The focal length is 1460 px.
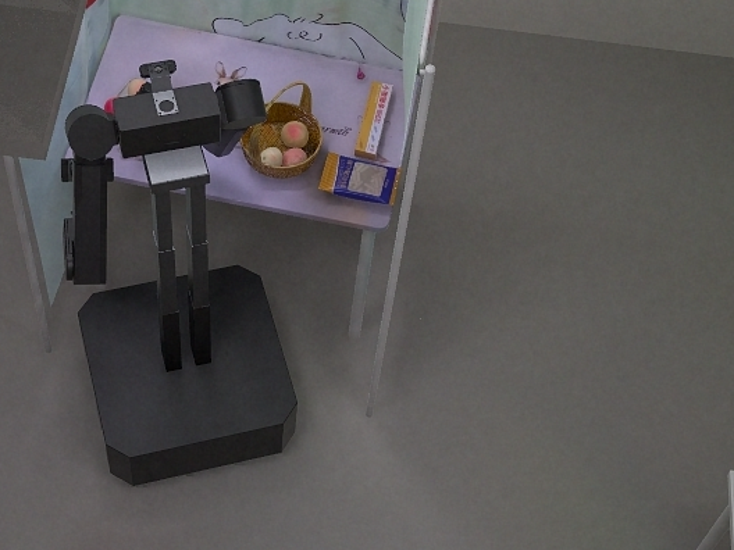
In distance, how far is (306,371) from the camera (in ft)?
16.149

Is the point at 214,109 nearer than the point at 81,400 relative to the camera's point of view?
Yes

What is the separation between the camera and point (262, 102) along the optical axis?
381.9cm

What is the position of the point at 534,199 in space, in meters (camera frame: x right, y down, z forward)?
(0.617, -0.279, 5.385)

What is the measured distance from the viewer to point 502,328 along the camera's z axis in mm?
5075

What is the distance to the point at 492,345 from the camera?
503.6cm

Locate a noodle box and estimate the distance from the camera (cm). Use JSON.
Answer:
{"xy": [381, 95], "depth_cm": 459.1}

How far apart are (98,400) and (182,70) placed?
1.073m

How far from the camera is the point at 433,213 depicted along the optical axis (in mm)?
5315

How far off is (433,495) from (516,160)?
141.3 cm

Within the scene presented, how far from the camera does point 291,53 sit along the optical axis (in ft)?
15.419

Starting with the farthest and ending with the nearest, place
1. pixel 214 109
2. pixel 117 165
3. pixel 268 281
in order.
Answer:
pixel 268 281, pixel 117 165, pixel 214 109

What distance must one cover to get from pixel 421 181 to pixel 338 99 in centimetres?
85.4

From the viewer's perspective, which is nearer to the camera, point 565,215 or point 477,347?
point 477,347

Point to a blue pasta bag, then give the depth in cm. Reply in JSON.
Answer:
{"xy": [352, 178], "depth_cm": 437.9}

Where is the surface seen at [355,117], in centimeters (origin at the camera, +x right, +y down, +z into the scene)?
(-3.7, -49.4, 458.0)

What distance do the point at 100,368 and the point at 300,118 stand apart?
100.6 cm

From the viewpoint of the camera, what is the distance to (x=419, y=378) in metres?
4.942

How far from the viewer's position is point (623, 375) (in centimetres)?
501.2
